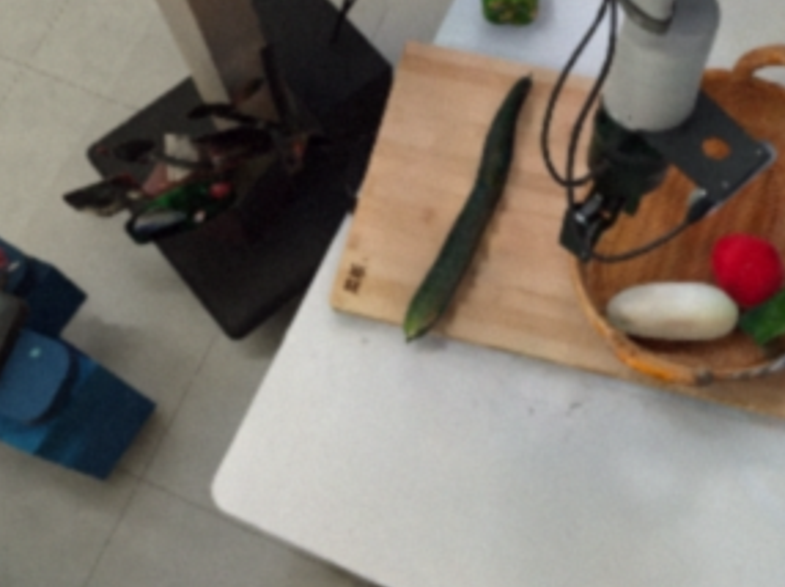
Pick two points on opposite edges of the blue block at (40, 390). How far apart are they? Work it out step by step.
True span ≈ 15.5 cm
Edge pixels: (11, 445), (64, 346)
Apparent span = √((64 − 11)² + (445 − 346)²) = 112 px
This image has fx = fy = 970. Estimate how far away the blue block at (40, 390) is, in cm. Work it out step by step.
Distance = focal length × true span / apparent span = 970 × 15.5 / 112 = 134.2 cm
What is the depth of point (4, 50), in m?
1.896
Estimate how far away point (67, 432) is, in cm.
138.1
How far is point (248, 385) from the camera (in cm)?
164.6
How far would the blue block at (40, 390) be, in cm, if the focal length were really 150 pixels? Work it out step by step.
Distance = focal length × true span / apparent span = 150 × 15.5 / 112 = 20.8 cm
